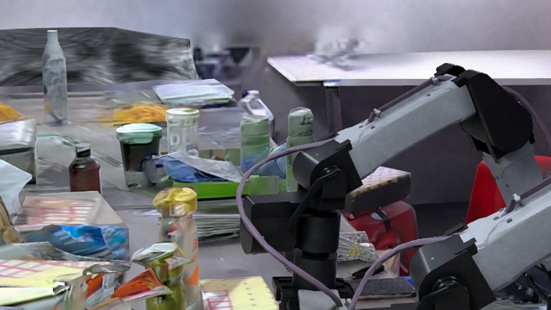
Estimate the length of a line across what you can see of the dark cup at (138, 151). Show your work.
Actual size ≈ 15.3 cm
Opposite edges: (138, 123), (138, 188)
Size in pixels = 188 − 123 = 65 px
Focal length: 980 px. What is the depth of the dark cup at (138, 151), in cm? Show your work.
Distance from the camera = focal length × actual size / size in pixels = 980 × 15.3 / 65 = 230.7 cm
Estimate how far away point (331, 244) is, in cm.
124.7
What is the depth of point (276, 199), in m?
1.227
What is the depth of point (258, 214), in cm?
121.4
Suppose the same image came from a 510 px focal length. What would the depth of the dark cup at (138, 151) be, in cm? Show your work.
Distance from the camera = focal length × actual size / size in pixels = 510 × 15.3 / 65 = 120.0 cm
